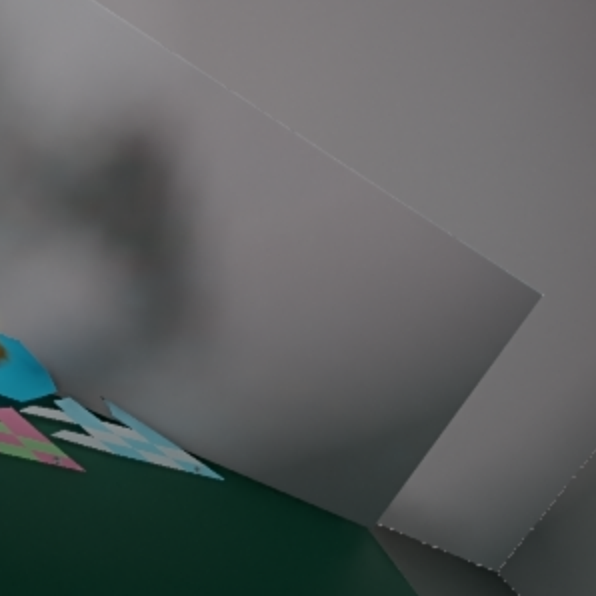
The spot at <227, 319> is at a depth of one hundred four centimetres.
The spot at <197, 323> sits one hundred two centimetres from the camera.
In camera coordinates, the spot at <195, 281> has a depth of one hundred one centimetres.
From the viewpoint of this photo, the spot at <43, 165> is ninety centimetres away.
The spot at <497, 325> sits one hundred eighteen centimetres from the camera.
